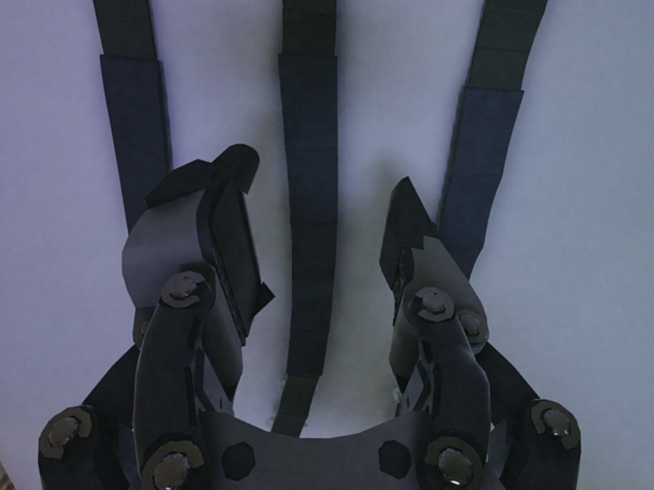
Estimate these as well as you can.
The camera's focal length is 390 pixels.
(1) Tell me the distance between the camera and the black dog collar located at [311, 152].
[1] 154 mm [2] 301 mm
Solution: [1] 154 mm
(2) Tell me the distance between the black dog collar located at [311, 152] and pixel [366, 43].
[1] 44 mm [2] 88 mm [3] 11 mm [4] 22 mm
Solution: [1] 44 mm
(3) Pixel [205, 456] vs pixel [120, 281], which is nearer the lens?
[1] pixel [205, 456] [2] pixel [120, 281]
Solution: [1] pixel [205, 456]
